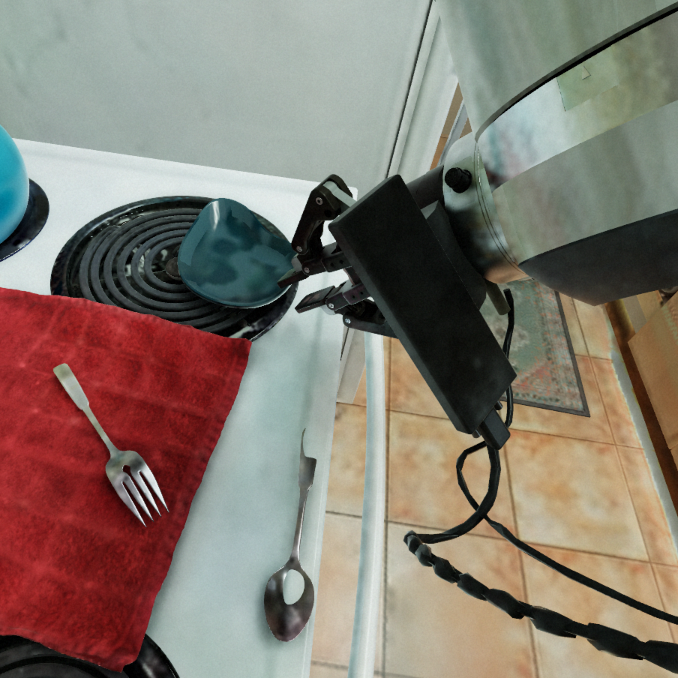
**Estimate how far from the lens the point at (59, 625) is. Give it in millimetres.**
250 mm

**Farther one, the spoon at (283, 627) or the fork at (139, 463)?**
The fork

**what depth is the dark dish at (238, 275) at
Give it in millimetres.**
462 mm

